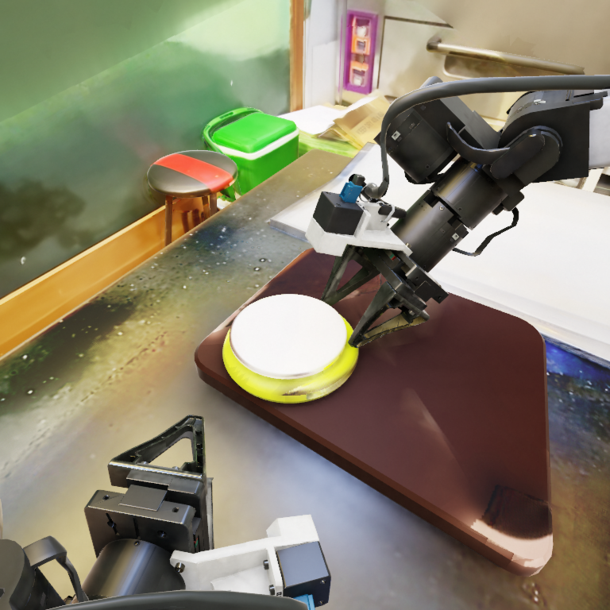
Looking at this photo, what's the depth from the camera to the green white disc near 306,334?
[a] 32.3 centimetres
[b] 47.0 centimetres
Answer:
b
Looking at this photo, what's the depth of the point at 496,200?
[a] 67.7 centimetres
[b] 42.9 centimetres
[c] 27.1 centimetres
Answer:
b
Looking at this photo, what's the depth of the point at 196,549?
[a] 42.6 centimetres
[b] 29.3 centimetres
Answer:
b
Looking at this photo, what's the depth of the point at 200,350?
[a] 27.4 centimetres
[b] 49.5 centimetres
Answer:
b
